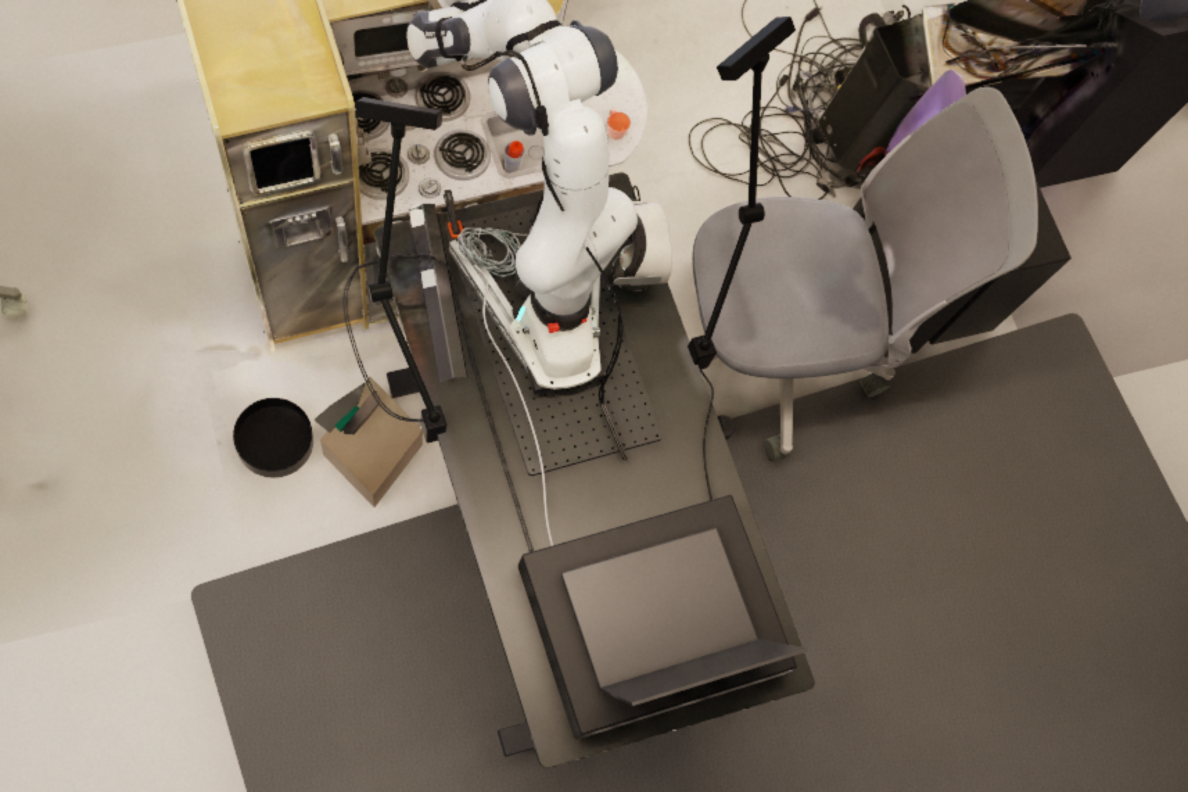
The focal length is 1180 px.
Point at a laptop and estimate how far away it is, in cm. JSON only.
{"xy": [657, 637], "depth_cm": 227.4}
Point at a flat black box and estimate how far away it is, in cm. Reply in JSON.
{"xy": [596, 716], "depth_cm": 224.1}
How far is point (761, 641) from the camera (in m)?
2.253
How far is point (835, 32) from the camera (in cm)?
366.4
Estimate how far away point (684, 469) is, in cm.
248.4
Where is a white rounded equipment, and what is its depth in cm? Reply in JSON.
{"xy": [659, 248], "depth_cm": 243.4}
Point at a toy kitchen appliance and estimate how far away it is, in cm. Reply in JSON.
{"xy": [254, 172], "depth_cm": 244.4}
